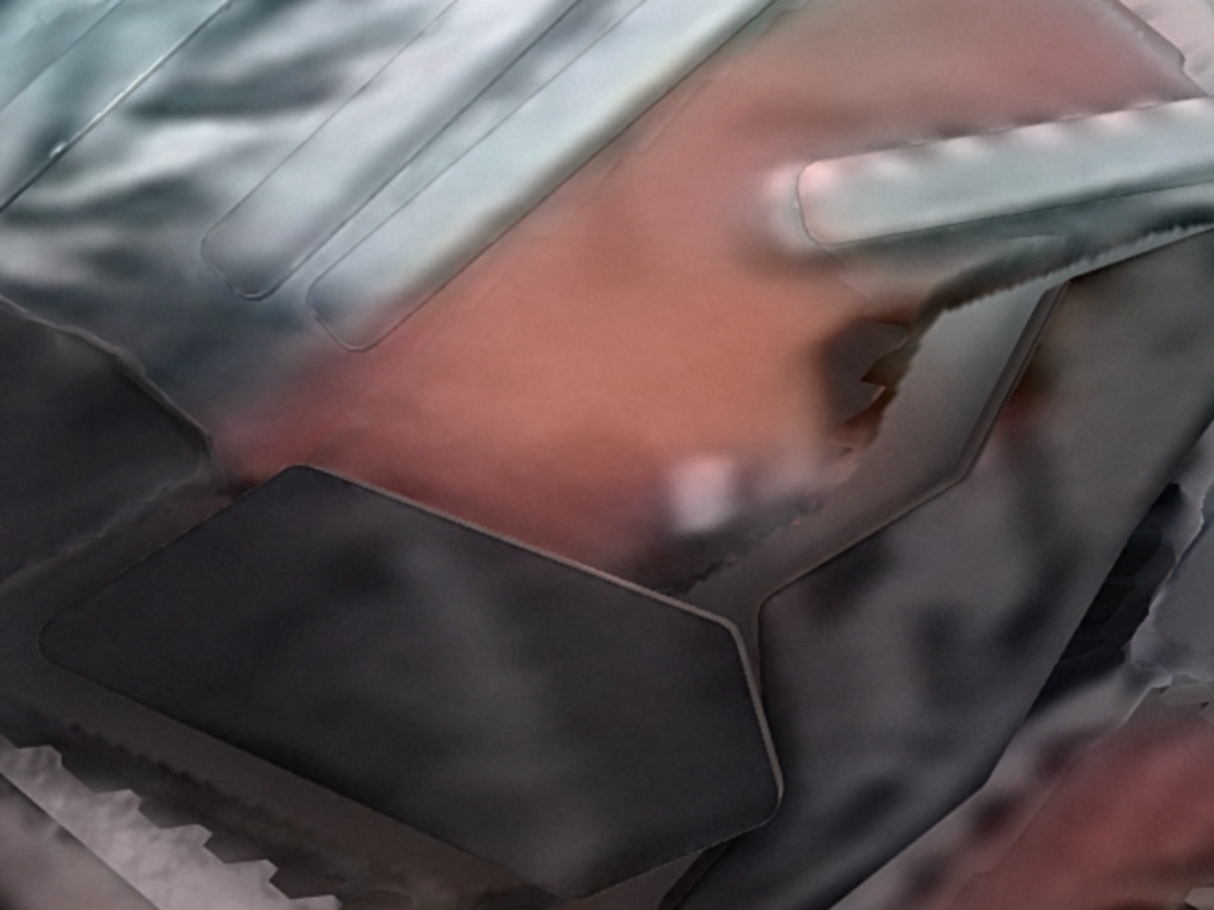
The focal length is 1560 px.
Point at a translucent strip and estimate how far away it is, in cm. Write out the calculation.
Pixel: (404, 275)
Endpoints: (593, 43), (650, 109)
Span in pixels = sqrt((650 - 593)^2 + (109 - 43)^2) = 87 px
Real span ≈ 1.1 cm
Distance = focal length * real span / span in pixels = 1560 * 1.1 / 87 = 19.7 cm
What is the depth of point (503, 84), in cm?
19.7
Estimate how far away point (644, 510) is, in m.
0.192
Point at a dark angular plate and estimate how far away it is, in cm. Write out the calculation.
Pixel: (217, 636)
Endpoints: (168, 542), (772, 816)
Span in pixels = sqrt((772 - 168)^2 + (816 - 542)^2) = 663 px
Real span ≈ 7.3 cm
Distance = focal length * real span / span in pixels = 1560 * 7.3 / 663 = 17.2 cm
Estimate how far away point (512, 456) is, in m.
0.192
